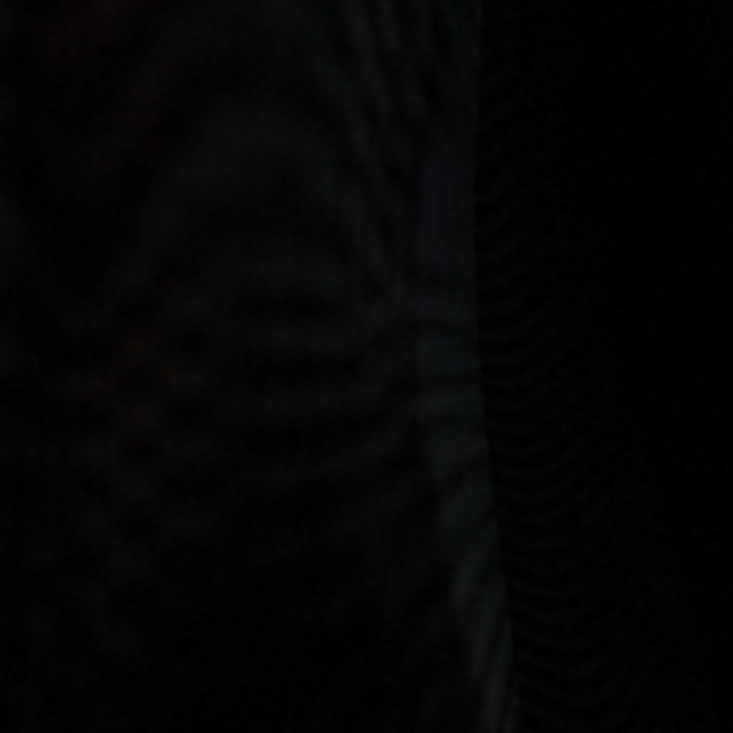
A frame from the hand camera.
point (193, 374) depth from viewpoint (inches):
2.7
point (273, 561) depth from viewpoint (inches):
2.6
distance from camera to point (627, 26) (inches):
6.6
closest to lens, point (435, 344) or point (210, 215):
point (210, 215)
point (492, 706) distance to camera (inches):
3.4
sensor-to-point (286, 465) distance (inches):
2.7
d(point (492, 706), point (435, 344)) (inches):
0.9
